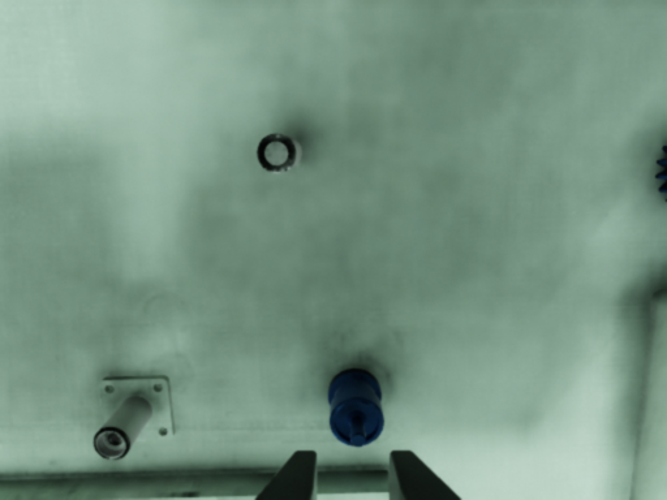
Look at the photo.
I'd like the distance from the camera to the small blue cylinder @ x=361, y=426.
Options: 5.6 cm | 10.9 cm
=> 10.9 cm
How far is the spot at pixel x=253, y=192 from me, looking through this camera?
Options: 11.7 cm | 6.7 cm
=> 11.7 cm
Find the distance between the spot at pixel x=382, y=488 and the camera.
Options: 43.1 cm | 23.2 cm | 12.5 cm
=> 12.5 cm
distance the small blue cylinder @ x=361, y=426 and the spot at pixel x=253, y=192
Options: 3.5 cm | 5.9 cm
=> 5.9 cm
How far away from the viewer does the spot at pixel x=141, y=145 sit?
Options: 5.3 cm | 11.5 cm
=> 11.5 cm
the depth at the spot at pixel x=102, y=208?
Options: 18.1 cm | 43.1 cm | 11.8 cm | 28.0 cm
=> 11.8 cm
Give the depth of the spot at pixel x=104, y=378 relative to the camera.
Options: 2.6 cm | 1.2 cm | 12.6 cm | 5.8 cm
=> 12.6 cm
